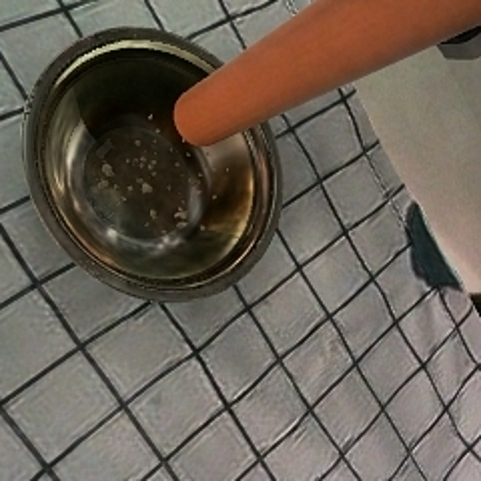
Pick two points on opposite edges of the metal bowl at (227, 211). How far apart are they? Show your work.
Real span ≈ 13.2 cm
Edges: (62, 50), (237, 282)
Span in the image = √((237 - 62)² + (282 - 50)²) = 291 px
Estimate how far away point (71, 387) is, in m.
0.30
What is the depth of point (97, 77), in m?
0.29
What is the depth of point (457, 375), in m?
0.45
